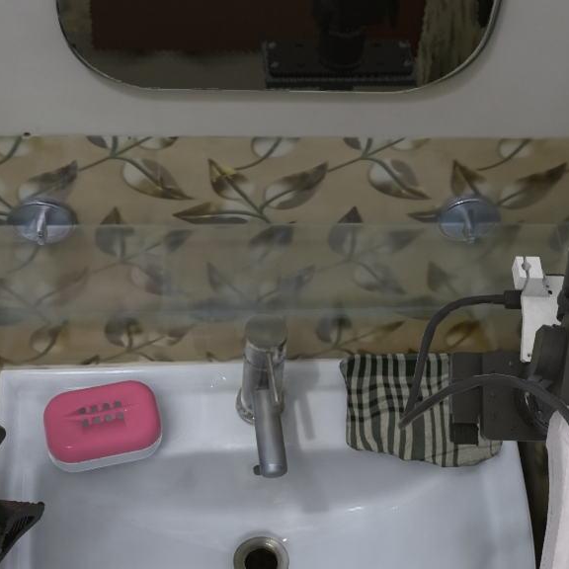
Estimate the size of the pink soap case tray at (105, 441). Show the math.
Real size ≈ 11.7 cm
Edge pixels: (44, 432), (159, 409)
Apparent size = √((159 - 44)² + (432 - 409)²) = 117 px
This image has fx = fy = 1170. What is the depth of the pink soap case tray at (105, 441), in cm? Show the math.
Distance from the camera = focal length × real size / apparent size = 1170 × 11.7 / 117 = 117.0 cm
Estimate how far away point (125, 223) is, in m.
1.09
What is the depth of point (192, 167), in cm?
104.1
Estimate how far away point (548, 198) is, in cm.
111.4
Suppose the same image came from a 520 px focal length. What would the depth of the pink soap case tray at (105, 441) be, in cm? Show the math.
Distance from the camera = focal length × real size / apparent size = 520 × 11.7 / 117 = 52.0 cm
